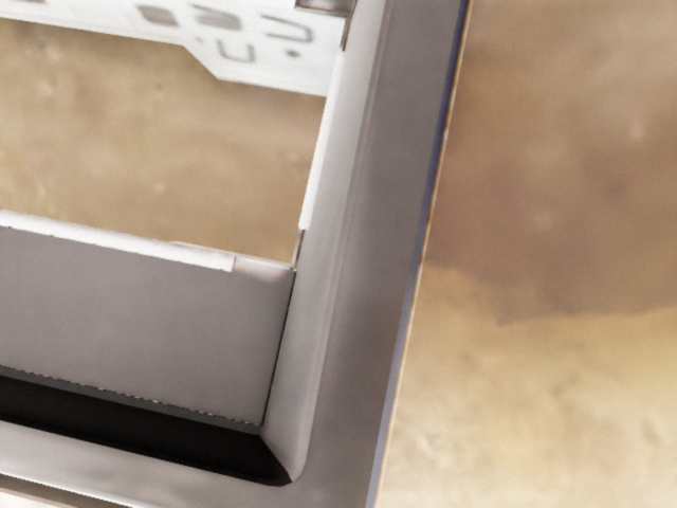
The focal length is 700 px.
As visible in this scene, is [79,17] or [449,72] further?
[79,17]

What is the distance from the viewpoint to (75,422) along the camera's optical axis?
125 millimetres

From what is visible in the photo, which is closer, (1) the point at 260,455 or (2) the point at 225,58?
(1) the point at 260,455

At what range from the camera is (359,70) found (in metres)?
0.126

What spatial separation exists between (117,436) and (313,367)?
3.7cm

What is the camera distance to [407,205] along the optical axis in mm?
116

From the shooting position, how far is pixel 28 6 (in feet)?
0.558

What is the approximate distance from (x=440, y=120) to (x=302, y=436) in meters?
0.058

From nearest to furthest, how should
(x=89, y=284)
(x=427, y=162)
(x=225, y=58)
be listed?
(x=427, y=162) → (x=89, y=284) → (x=225, y=58)

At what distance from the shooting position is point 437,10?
118 mm

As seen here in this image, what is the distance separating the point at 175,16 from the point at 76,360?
0.258 ft

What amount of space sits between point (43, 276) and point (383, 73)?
0.077 meters

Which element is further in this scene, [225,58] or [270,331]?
[225,58]

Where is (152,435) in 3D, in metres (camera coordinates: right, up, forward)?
(-0.033, -0.032, 0.125)

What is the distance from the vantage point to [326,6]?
0.144m

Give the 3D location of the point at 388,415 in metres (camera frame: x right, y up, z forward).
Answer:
(0.008, -0.026, 0.115)

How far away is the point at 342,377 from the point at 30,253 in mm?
69

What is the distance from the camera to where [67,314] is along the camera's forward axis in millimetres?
136

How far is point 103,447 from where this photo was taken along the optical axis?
0.122 m

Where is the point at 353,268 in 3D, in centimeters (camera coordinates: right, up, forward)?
(0.3, -0.2, 11.6)

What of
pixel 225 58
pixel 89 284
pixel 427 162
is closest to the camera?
pixel 427 162

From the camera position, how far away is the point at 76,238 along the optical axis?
0.454 feet

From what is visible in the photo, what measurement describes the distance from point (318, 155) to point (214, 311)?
3.6 cm
